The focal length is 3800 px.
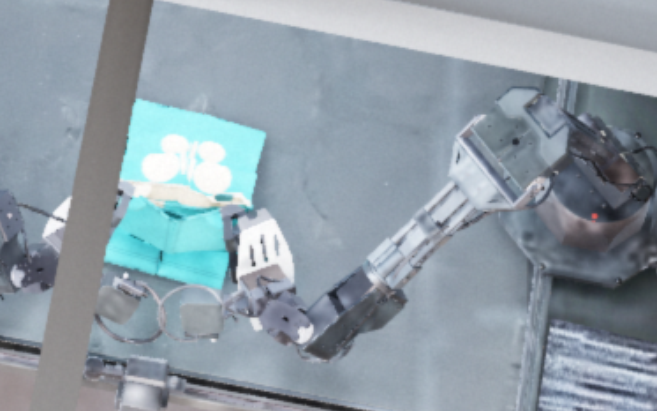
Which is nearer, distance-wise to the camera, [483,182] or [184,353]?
[483,182]

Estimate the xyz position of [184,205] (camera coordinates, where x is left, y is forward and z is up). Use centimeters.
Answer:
(16.4, 431.3, 0.0)

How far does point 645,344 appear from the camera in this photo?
439.3cm

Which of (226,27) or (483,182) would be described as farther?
(226,27)

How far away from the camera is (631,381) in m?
4.370

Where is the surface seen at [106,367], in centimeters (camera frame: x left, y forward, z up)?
(24.9, 425.8, -18.2)

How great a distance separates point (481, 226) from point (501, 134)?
40.5 centimetres

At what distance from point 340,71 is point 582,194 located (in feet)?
1.119

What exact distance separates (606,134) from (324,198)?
34.1 cm

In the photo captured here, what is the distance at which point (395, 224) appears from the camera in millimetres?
4413

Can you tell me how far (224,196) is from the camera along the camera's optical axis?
430.0 cm

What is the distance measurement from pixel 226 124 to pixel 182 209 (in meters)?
0.152

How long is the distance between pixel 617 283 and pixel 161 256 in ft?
1.727

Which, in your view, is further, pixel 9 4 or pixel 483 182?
pixel 9 4

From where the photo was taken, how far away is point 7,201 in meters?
4.067

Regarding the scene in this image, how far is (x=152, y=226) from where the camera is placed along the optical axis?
4308 mm

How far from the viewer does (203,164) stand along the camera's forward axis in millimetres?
4368

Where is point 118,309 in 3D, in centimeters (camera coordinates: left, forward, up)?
(23.0, 417.8, -11.4)

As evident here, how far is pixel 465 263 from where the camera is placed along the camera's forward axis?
440.5 cm

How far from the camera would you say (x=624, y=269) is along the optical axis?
439.8 cm

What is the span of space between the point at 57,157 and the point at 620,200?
0.651m
